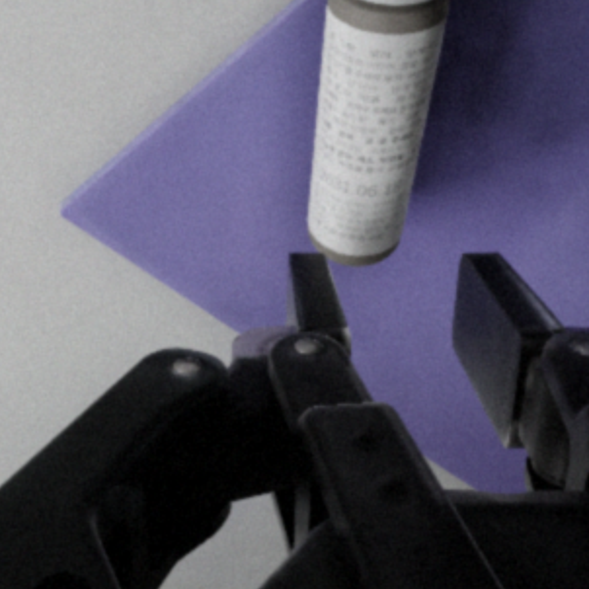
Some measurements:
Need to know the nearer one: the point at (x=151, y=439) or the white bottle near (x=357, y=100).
point at (x=151, y=439)
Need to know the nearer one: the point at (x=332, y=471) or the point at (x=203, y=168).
point at (x=332, y=471)
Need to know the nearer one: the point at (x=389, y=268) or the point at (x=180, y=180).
point at (x=180, y=180)
